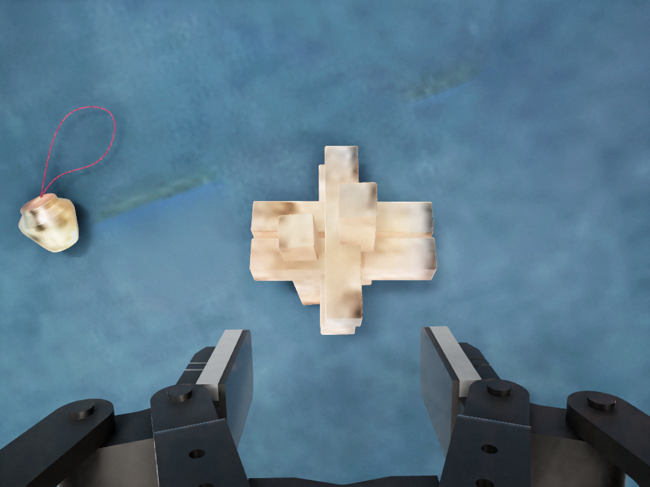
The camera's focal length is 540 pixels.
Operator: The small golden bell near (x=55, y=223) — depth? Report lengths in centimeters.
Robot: roughly 23 centimeters
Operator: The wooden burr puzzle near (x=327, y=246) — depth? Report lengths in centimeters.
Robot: roughly 20 centimeters
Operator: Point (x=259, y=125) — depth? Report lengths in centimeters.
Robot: roughly 24 centimeters
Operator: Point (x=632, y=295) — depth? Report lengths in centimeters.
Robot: roughly 26 centimeters
